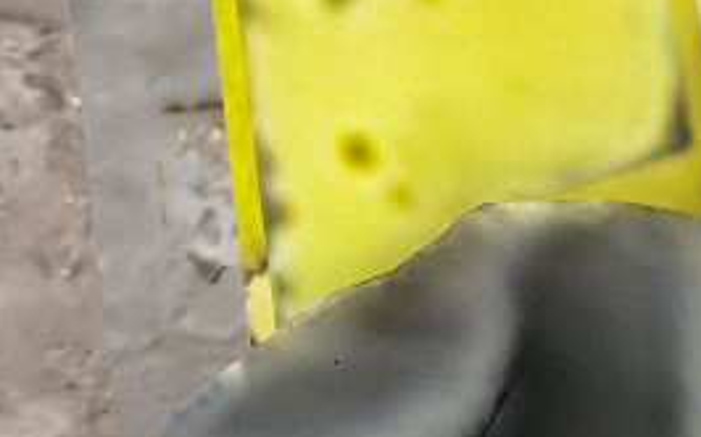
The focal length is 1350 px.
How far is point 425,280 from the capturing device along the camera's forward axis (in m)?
0.136

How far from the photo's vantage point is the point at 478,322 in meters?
0.136

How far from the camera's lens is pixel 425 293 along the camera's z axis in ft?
0.445

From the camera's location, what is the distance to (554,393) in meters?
0.138

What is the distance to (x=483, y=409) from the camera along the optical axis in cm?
13.7

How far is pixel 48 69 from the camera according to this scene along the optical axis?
86.1 centimetres

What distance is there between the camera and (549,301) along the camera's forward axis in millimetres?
137

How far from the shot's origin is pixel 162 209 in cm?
65.3

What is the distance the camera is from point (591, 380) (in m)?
0.138
